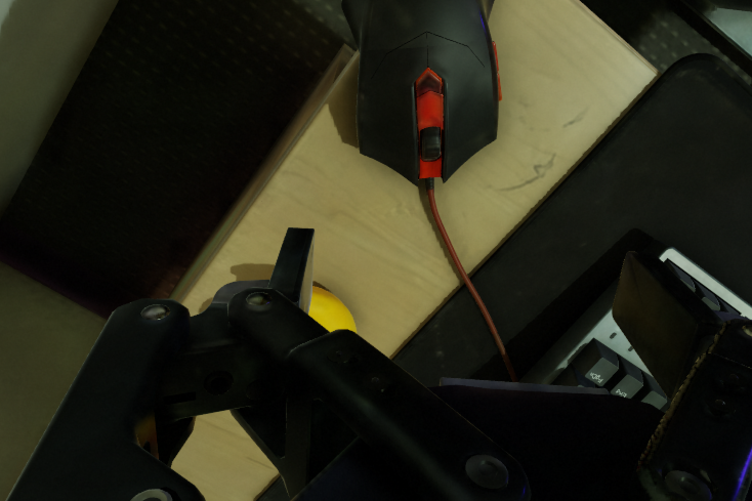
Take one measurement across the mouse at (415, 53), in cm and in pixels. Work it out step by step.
True size ≈ 6.0 cm
Endpoints: (359, 56), (496, 50)
Size in the image = √((496 − 359)² + (56 − 50)²) = 137 px
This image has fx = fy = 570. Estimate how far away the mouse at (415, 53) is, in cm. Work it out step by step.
Depth = focal length × true size / size in the image = 570 × 6.0 / 137 = 25.0 cm
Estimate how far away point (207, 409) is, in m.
0.11
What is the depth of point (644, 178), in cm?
29.9
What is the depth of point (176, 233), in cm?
115.9
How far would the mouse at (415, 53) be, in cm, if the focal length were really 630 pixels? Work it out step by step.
Depth = focal length × true size / size in the image = 630 × 6.0 / 137 = 27.6 cm
